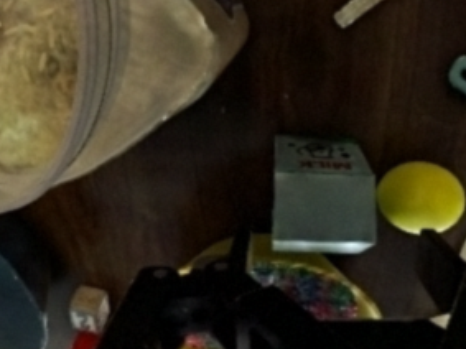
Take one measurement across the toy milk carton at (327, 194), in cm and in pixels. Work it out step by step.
Real size ≈ 5.1 cm
Opposite edges: (273, 193), (375, 195)
Apparent size = √((375 − 273)² + (195 − 193)²) = 102 px
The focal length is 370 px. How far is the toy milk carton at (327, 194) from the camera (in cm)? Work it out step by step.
Distance from the camera = focal length × real size ÷ apparent size = 370 × 5.1 ÷ 102 = 18.5 cm
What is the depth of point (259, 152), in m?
0.234
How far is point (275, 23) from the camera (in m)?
0.188
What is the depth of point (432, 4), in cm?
17.6
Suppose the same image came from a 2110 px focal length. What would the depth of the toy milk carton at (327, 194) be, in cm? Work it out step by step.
Distance from the camera = focal length × real size ÷ apparent size = 2110 × 5.1 ÷ 102 = 105.5 cm
